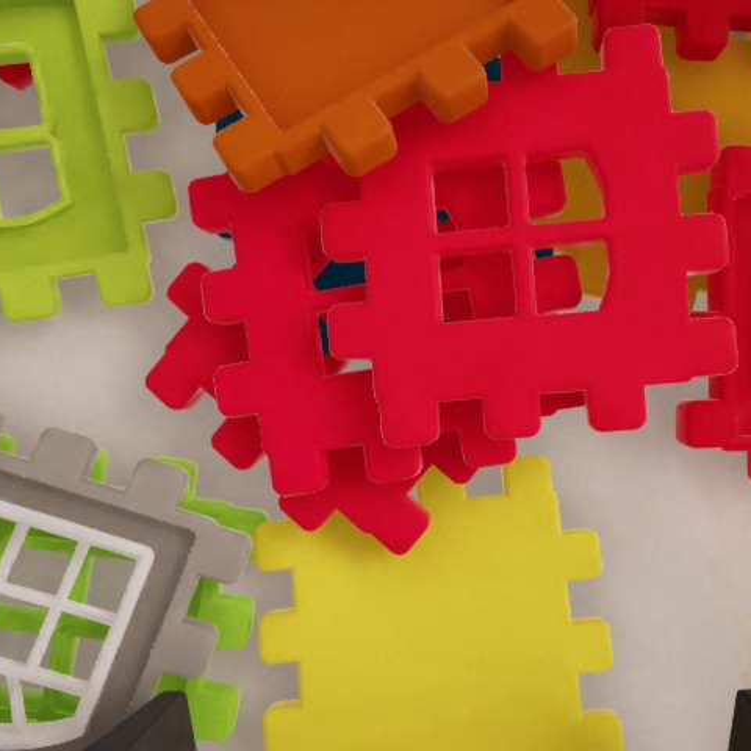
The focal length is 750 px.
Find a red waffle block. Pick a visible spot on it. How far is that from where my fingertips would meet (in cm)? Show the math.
Where the fingertips would meet: pixel (460, 724), depth ~ 10.4 cm
Red waffle block: pixel (654, 338), depth ~ 10.1 cm
Forward = object depth - fingertip depth = 10.1 - 10.4 = -0.3 cm
Right of the fingertips ~ 2.6 cm
Down from the fingertips ~ -5.3 cm
Distance = sqrt(forward**2 + right**2 + down**2) = sqrt((-0.3)**2 + 2.6**2 + (-5.3)**2) = 5.9 cm
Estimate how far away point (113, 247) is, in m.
0.123
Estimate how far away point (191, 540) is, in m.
0.117
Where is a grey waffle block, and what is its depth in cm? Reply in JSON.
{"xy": [61, 463], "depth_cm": 11.2}
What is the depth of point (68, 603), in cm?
11.1
